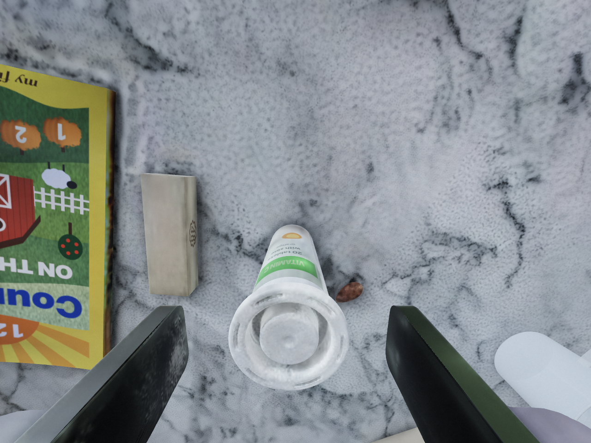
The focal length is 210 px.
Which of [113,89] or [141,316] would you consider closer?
[113,89]

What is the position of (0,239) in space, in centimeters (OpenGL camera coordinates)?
(-18.1, -1.1, -13.0)

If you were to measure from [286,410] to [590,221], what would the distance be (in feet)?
0.85

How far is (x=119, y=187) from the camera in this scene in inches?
5.29

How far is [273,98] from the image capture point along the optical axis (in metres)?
0.12

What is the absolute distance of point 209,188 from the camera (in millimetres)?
135

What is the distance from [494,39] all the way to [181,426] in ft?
1.14

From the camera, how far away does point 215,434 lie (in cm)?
18.0

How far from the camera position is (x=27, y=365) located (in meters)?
0.16

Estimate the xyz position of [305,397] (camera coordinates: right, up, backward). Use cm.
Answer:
(0.8, -14.2, -17.2)

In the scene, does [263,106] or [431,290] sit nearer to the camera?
[263,106]

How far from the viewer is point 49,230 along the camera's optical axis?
0.13 metres

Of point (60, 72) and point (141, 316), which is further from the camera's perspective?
point (141, 316)

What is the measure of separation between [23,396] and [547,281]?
0.41 m

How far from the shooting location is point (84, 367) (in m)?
0.15

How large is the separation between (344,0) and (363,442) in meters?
0.32

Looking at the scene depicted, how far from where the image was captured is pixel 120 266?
0.480 ft
